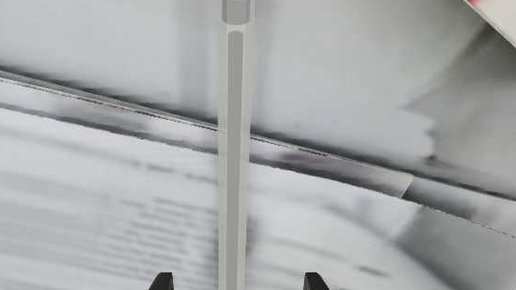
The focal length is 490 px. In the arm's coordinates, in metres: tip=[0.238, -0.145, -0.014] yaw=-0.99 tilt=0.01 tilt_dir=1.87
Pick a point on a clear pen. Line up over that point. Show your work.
Clear pen: pixel (237, 94)
Where the gripper would land: (238, 240)
Offset right in the picture ≈ -0.001 m
Offset up in the picture ≈ 0.046 m
Picture right, in the arm's axes = (cos(yaw), sin(yaw)) = (cos(-0.99), sin(-0.99)) = (0.549, -0.836)
Picture up, in the arm's axes = (-sin(yaw), cos(yaw)) = (0.836, 0.549)
Move = offset right × picture right + offset up × picture up = -0.001 × (0.549, -0.836) + 0.046 × (0.836, 0.549) = (0.038, 0.026) m
Goal = tip + move = (0.238, -0.145) + (0.038, 0.026) = (0.276, -0.119) m
Distance to move = √(0.038² + 0.026²) = 0.046 m
Already lined up (within 0.02 m)? 0.046 ≥ 0.02, so no
